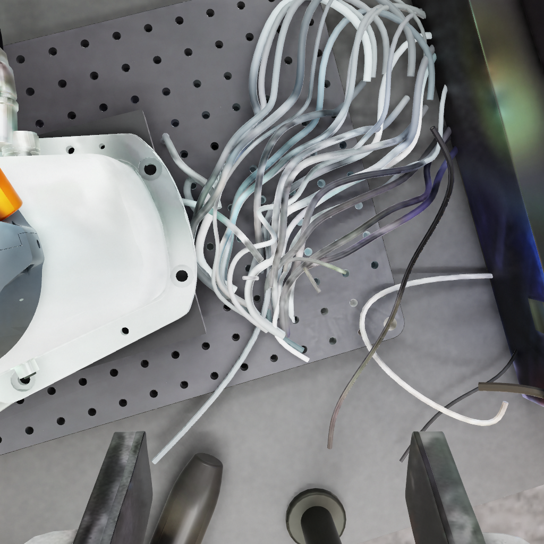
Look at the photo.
Is the surface at (468,536) set back farther from the camera than the dark cylinder located at (198,505)?
Nope
Find which of the surface at (515,448) and the surface at (86,342) lies farther from the camera. Tell me briefly.
My answer is the surface at (515,448).
What's the as-the-crow-flies distance from the dark cylinder located at (198,505) to the surface at (496,313)? Tell me briefly.
Roughly 299 millimeters.
